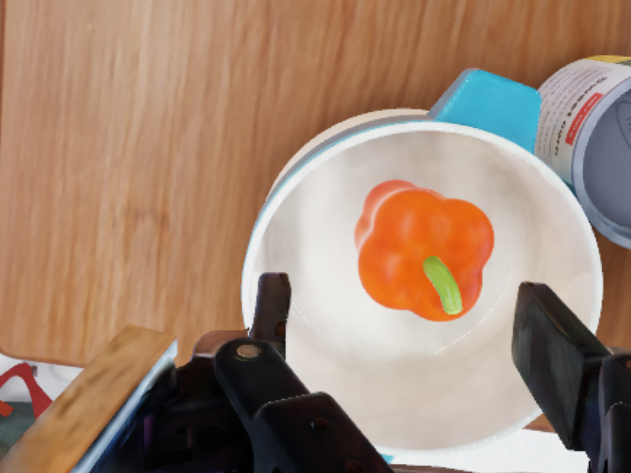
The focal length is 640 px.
how wide the orange-red toy pepper is, in meters?
=> About 0.053 metres, judging by the image.
